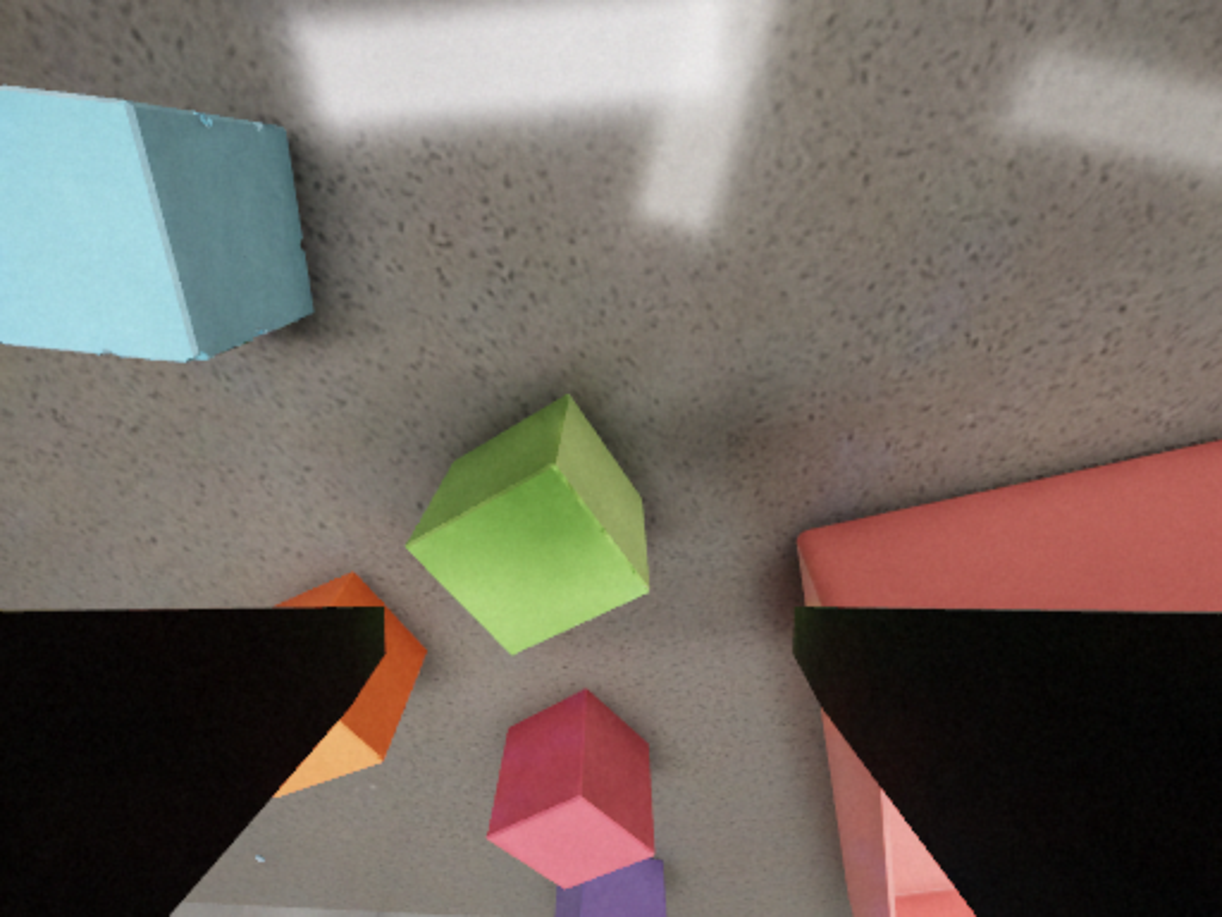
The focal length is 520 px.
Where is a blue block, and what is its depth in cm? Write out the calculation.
Position in the image: (173, 232)
Edge pixels: (157, 105), (157, 360)
Span in pixels = 360 - 105 = 255 px
Actual span ≈ 5.6 cm
Depth = focal length * actual span / span in pixels = 520 * 5.6 / 255 = 11.4 cm
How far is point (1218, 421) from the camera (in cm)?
20.0
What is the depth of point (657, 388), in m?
0.195
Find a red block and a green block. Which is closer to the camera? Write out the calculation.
Red block: at (547, 796), depth ≈ 23.4 cm
Green block: at (504, 557), depth ≈ 16.2 cm
Comparison: 16.2 < 23.4
Closer: green block
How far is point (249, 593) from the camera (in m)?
0.244
